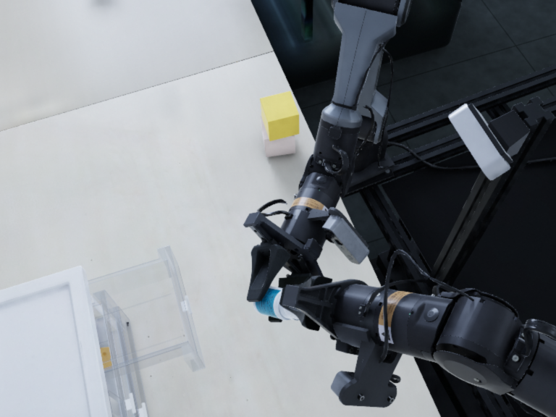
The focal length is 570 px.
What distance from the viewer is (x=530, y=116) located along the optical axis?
58.6 cm

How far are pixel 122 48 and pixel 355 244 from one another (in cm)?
86.3

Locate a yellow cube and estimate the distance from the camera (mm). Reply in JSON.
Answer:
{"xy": [283, 124], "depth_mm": 1068}

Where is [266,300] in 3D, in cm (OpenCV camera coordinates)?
(-1.4, 11.1, 69.3)

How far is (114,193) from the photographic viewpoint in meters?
1.131

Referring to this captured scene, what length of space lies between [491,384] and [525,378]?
27 millimetres

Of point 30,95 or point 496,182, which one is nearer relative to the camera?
point 496,182

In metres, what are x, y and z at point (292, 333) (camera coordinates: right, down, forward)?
(0.024, 0.214, 0.980)

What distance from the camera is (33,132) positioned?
1.213 metres

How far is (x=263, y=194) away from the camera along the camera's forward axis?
3.664 feet

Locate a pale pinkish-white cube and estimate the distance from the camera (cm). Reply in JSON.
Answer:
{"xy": [279, 148], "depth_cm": 113.7}

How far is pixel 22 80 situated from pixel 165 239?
542 mm

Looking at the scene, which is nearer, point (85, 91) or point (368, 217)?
point (85, 91)

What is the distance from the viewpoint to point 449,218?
1.079m

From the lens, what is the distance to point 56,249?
1.077 m

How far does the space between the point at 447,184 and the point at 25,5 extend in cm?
109.0

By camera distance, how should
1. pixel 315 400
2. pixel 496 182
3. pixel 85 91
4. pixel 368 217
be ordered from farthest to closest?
1. pixel 368 217
2. pixel 85 91
3. pixel 315 400
4. pixel 496 182

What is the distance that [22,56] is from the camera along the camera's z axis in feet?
4.341

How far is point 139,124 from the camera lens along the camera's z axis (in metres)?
1.213
